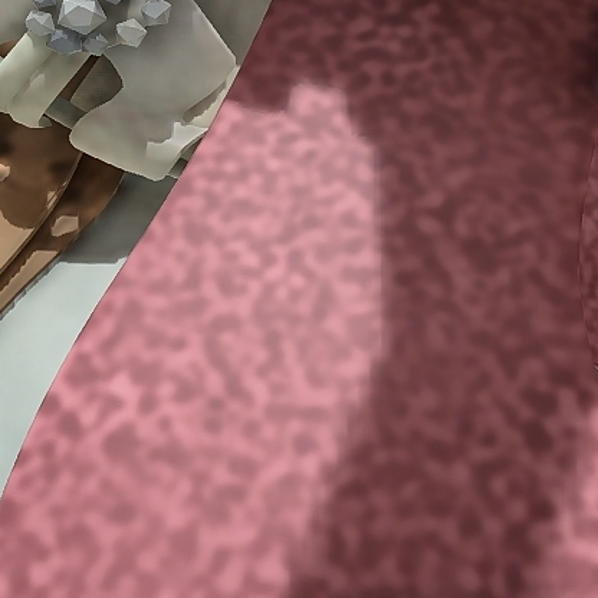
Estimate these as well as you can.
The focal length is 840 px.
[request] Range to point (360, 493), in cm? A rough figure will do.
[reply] I'd estimate 10 centimetres.
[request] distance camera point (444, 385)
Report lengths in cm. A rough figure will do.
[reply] Point (444, 385) sits about 11 centimetres away.
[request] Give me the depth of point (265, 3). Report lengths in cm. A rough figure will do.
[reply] Somewhere near 23 centimetres.
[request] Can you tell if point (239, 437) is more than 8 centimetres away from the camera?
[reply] yes
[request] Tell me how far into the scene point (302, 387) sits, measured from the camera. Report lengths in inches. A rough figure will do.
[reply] 4 inches from the camera.
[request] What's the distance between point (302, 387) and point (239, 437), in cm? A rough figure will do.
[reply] It's about 1 centimetre.
